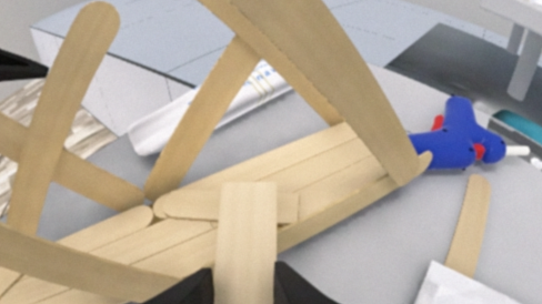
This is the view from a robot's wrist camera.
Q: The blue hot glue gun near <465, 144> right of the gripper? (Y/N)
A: Y
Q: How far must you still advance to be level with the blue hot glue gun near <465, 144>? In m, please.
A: 0.095 m
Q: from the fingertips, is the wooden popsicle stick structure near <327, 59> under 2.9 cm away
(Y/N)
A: N
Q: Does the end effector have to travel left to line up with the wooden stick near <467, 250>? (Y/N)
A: N
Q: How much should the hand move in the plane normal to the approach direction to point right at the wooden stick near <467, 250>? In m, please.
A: right 0.120 m, down 0.024 m
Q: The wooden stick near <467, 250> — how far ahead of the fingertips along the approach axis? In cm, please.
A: 4.7 cm
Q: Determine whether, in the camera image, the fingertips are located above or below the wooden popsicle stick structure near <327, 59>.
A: below
